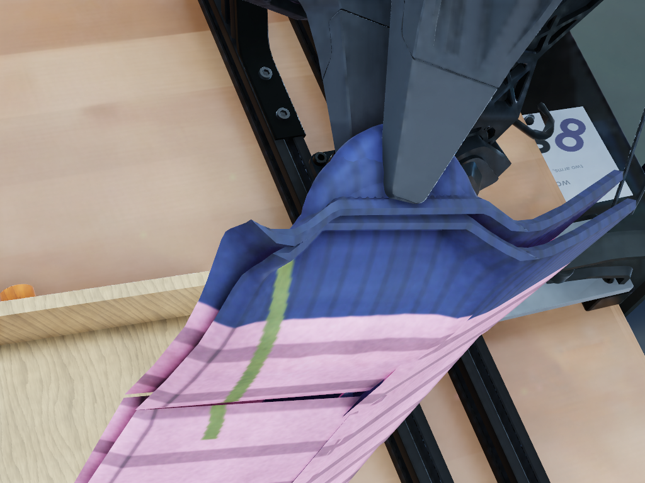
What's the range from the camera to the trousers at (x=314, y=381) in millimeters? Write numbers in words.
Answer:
four hundred seventeen millimetres
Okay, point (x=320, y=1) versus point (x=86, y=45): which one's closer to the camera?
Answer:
point (x=320, y=1)
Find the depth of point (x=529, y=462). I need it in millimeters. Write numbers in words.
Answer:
seven hundred ninety-eight millimetres
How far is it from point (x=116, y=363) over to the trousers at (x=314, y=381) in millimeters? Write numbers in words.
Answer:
three hundred sixty-three millimetres
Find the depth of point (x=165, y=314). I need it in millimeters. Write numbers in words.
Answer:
seven hundred eighty millimetres
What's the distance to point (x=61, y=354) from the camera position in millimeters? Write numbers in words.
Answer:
seven hundred fifty-five millimetres
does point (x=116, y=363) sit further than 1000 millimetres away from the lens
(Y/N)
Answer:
N
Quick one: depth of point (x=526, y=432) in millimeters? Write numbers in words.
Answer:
eight hundred seven millimetres
